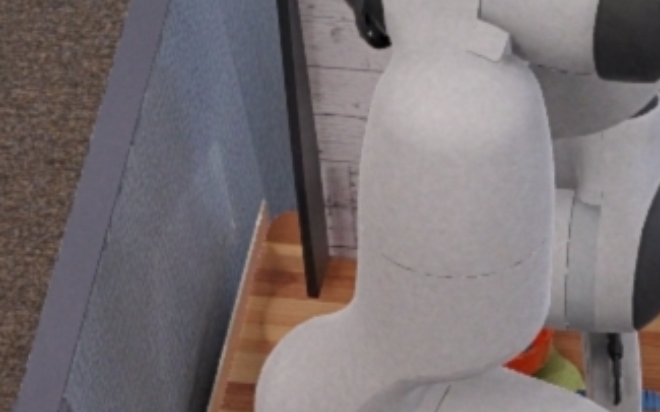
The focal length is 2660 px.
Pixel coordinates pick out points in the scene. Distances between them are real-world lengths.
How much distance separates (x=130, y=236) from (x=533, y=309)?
53.1 cm

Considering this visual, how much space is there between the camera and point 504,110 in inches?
55.73

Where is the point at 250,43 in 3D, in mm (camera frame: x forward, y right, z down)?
(2323, -69, -142)

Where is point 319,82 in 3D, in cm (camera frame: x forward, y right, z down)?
(204.6, -0.8, -9.5)

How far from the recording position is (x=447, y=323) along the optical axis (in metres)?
1.49

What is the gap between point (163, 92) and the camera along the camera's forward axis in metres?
2.05

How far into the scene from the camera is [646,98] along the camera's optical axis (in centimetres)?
162.0

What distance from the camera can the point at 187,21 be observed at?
2113mm

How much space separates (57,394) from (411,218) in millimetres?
455

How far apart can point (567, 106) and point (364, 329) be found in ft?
0.64

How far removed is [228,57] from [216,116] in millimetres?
63

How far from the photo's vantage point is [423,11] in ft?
4.75

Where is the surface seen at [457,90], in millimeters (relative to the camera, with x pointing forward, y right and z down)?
(1415, 68, -61)

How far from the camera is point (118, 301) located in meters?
1.94

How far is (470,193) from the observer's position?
4.676 ft

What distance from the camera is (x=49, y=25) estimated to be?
10.418ft
